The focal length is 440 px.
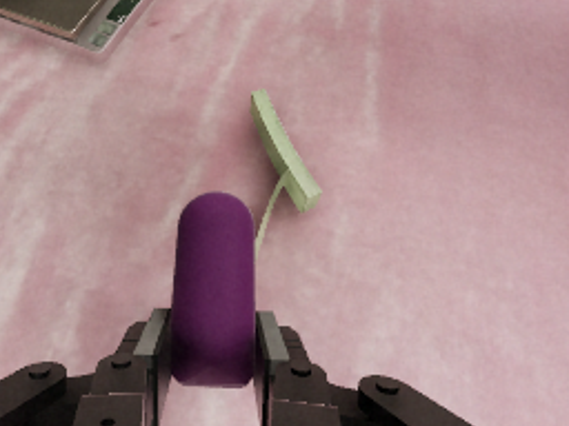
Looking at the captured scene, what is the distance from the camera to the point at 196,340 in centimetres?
11.8

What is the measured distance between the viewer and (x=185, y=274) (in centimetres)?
12.7

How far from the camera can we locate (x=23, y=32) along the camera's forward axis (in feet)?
0.888

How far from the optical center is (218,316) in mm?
121

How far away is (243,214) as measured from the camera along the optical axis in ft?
0.456

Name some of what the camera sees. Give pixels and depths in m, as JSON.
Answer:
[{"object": "purple block", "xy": [227, 313], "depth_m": 0.122}]
